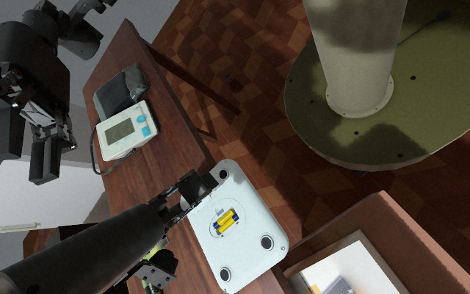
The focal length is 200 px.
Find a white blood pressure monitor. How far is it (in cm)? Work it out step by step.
Location: (125, 129)
Endpoints: (99, 145), (153, 118)
Size in the image = √((153 - 99)² + (145 - 118)²) = 60 px
Physical size ≈ 13.9 cm
Depth = focal length × physical size / size in the image = 200 × 13.9 / 60 = 46.3 cm
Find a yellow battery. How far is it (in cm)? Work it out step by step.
Location: (225, 219)
Endpoints: (214, 227), (234, 210)
Size in the image = √((234 - 214)² + (227 - 210)²) = 26 px
Physical size ≈ 4.4 cm
Depth = focal length × physical size / size in the image = 200 × 4.4 / 26 = 33.8 cm
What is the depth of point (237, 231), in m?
0.311
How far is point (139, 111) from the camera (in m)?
0.508
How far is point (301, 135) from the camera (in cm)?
74.6
